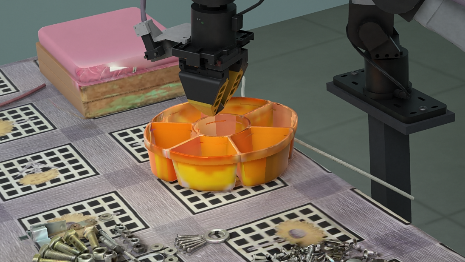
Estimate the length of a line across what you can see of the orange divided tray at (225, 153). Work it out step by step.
Real size ~ 18.8 cm
Edge pixels: (148, 152), (294, 136)
Size in pixels = sqrt((294 - 148)**2 + (152 - 136)**2) = 147 px
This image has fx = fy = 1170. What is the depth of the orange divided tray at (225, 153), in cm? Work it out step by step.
Distance = focal length * real size / size in pixels = 1170 * 18.8 / 147 = 149.6 cm
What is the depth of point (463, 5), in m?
1.243
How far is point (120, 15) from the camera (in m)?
1.911
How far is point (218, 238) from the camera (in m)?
1.356
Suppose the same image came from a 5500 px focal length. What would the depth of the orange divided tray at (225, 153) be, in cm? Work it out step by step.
Distance = focal length * real size / size in pixels = 5500 * 18.8 / 147 = 703.4 cm
